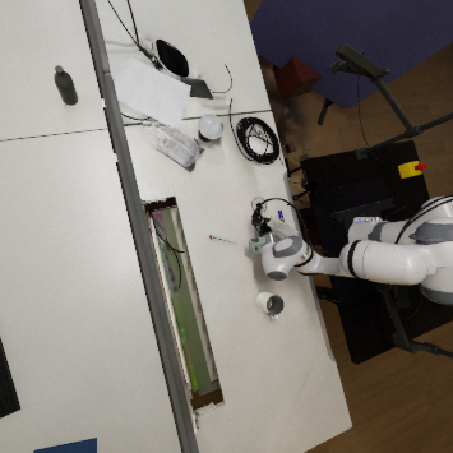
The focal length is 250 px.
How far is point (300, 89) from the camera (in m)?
2.076
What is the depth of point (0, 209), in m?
0.946
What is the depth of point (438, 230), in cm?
59.4
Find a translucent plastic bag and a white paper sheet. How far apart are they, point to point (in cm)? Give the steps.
Translucent plastic bag: at (152, 129), depth: about 110.7 cm
White paper sheet: at (152, 86), depth: about 112.1 cm
Difference across the image: about 20.0 cm
Depth difference = 112.1 - 110.7 = 1.4 cm
Total distance = sqrt(difference across the image^2 + depth difference^2) = sqrt(20.0^2 + 1.4^2) = 20.0 cm
